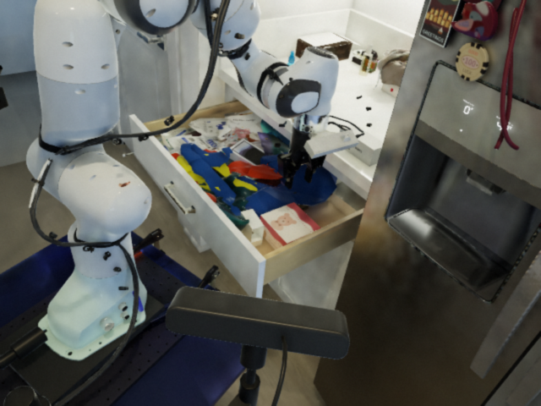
Query: Which one is more in the foreground, the white drawer located at (210, 222) or the dark red cord located at (505, 74)?
Result: dark red cord
Query: Is the small white box located at (259, 233) more than 200 cm from where the picture was taken?
Result: No
Query: I need to know which of the postcard fridge magnet located at (444, 17) and the white packets located at (215, 125) is farther from the camera.
Result: white packets
Query: Measure the dark red cord located at (505, 74) to the small white box located at (259, 233), straight line. Answer in centimetres. Just the number.
Result: 74.2
Query: What's the depth to the point at (346, 12) in centimetres? Just the number.
Result: 182.3
Query: How much distance separates the camera from the point at (243, 242) in centimetres? Just the number.
Result: 105.9
